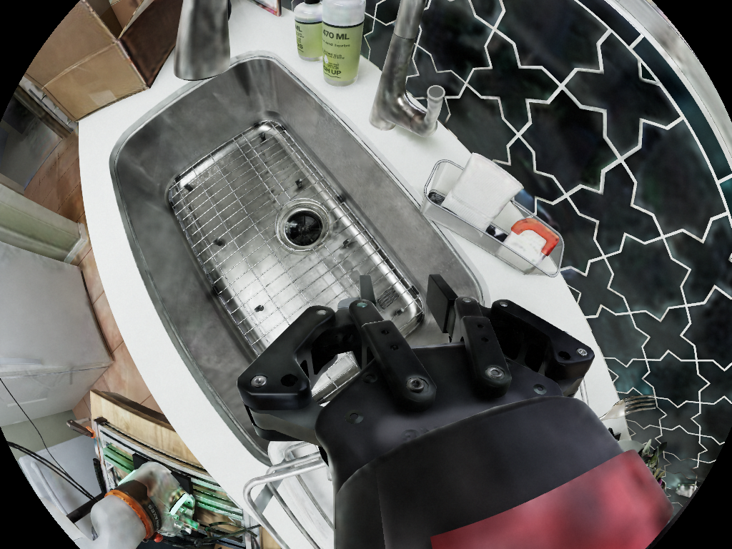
From where the picture was taken, the faucet at pixel (393, 103) is about 33.2 centimeters away.
Depth aside, aligning with the clear sponge holder at pixel (436, 195) needs a move of 9.8 centimeters to the right and 3.6 centimeters up.
The gripper is lined up with the taller green soap bottle at pixel (344, 69) once it moves 3.7 centimeters to the left and 25.2 centimeters up.
The gripper's remaining advance to be level with the clear sponge holder at pixel (436, 195) is 23.7 centimeters.
Pointing the TCP at the faucet at pixel (393, 103) means moving it in the image up.
